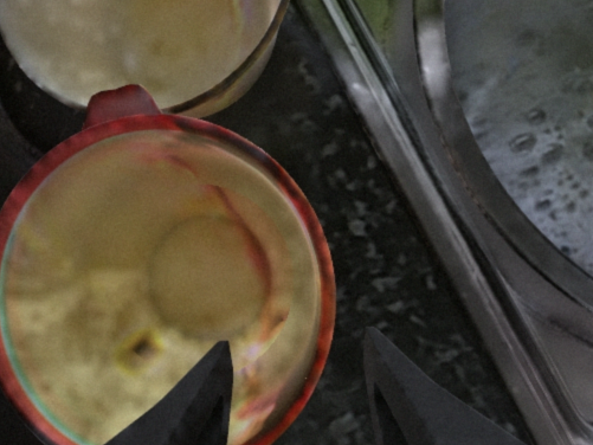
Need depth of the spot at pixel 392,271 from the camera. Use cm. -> 18.5 cm
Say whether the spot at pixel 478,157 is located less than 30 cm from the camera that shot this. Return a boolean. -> True
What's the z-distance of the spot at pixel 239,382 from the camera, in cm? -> 16.2 cm
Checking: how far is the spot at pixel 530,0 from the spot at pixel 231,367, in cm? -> 26.4 cm
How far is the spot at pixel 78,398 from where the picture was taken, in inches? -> 5.6 in
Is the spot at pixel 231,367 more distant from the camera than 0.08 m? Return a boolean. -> True
